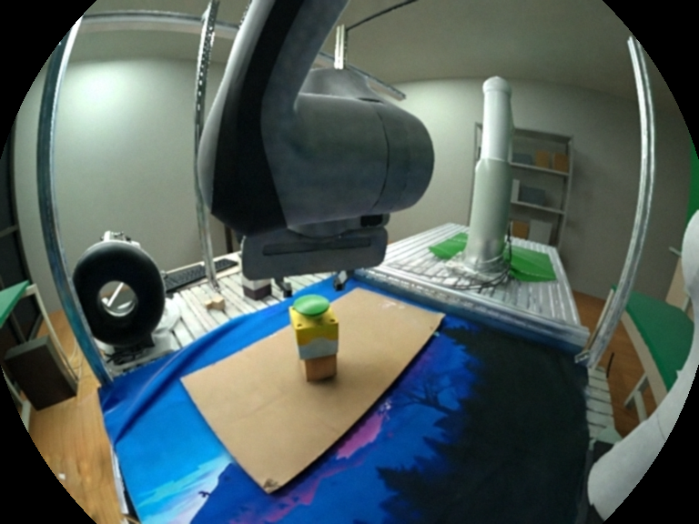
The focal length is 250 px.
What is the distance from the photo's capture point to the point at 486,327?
0.594 m

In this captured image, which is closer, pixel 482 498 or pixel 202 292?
pixel 482 498

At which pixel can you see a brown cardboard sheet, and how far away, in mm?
(276, 416), 336 mm

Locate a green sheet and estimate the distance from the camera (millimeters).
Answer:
(541, 269), 872 millimeters

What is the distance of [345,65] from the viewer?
2.090 ft

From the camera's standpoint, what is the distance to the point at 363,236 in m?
0.327

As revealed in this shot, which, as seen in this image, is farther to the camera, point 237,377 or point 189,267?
point 189,267

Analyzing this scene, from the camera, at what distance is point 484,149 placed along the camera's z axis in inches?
30.17

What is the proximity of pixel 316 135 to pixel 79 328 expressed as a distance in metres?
0.511

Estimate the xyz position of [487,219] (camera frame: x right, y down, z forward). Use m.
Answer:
(0.439, -0.135, 0.709)

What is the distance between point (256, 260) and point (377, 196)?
190mm

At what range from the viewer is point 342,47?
0.598m

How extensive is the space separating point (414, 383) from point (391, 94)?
1.662 m

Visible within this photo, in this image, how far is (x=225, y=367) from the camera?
1.392 ft

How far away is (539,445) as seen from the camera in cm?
24.7

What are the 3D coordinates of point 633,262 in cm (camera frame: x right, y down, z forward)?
(60.1, 0.1, 28.1)

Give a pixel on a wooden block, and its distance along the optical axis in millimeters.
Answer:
(308,367), 404 millimeters

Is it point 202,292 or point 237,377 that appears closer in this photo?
point 237,377

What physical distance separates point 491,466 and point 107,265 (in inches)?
29.82

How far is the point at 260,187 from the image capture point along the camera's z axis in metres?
0.118
